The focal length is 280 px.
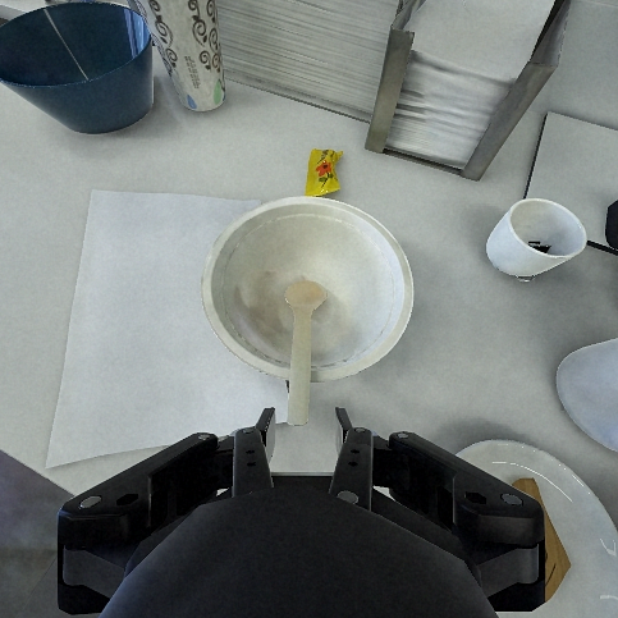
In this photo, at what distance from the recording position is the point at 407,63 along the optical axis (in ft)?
0.871

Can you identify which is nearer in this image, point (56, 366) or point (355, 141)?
point (56, 366)

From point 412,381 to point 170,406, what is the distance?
0.195 metres

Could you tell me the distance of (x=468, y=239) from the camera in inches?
11.61

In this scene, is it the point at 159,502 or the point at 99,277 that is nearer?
the point at 159,502

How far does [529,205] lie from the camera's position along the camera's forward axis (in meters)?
0.257

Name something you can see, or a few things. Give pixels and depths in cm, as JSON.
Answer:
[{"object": "blue bowl", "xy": [108, 58], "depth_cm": 38.6}, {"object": "white paper cup", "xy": [187, 26], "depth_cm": 29.4}, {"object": "white bowl", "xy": [245, 319], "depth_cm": 22.8}, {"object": "yellow packet", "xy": [324, 169], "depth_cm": 31.9}, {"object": "white tea cup", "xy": [540, 219], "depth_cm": 26.5}, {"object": "napkin holder", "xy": [398, 55], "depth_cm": 26.3}]

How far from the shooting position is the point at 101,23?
36.5 cm

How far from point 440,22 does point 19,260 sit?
1.537 feet

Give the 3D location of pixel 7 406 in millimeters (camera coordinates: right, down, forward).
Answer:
(-237, 77, 220)

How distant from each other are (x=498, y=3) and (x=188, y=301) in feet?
1.371

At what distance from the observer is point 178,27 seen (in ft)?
0.962

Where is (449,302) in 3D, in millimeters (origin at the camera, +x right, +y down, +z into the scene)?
(131, -5, 264)

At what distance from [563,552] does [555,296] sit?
7.99 inches

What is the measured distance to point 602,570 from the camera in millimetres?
171

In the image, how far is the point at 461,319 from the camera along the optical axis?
0.257 m

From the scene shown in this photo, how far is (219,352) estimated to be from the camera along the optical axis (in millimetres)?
239

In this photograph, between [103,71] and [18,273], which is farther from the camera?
[103,71]
